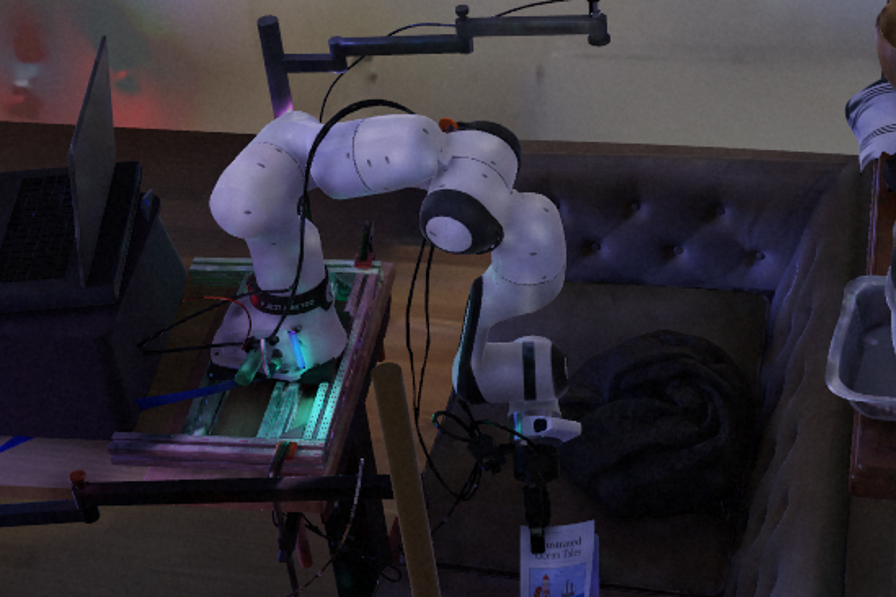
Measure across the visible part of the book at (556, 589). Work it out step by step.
True size ≈ 12.3 cm
Edge pixels: (521, 589), (598, 589)
Size in the image = 598 − 521 = 77 px
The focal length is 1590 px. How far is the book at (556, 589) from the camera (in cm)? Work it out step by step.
Depth = focal length × true size ÷ size in the image = 1590 × 12.3 ÷ 77 = 254.0 cm
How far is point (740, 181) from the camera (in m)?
3.100
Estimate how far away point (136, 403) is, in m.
2.575
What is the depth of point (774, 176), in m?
3.082
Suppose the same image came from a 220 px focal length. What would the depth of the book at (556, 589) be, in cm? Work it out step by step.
Depth = focal length × true size ÷ size in the image = 220 × 12.3 ÷ 77 = 35.1 cm
